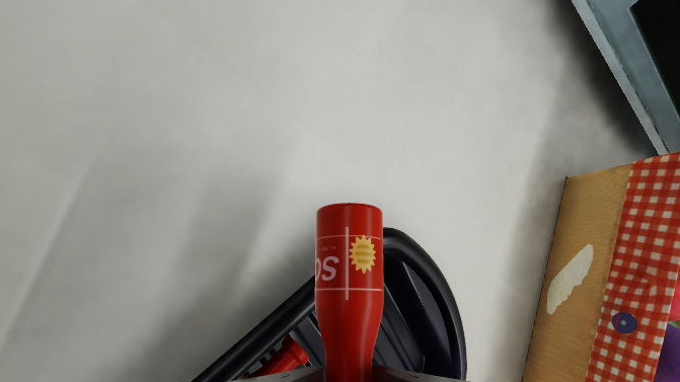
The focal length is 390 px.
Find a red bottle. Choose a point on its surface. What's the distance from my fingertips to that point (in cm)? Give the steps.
Where the fingertips would meet: pixel (350, 374), depth ≈ 16.1 cm
Red bottle: pixel (355, 256), depth ≈ 14.9 cm
Forward = object depth - fingertip depth = 14.9 - 16.1 = -1.2 cm
Right of the fingertips ≈ 0.1 cm
Down from the fingertips ≈ -4.9 cm
Straight-line distance = sqrt(forward^2 + right^2 + down^2) = sqrt((-1.2)^2 + 0.1^2 + (-4.9)^2) = 5.0 cm
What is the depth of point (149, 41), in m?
0.16
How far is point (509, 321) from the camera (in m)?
0.34
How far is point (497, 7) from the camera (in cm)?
28.1
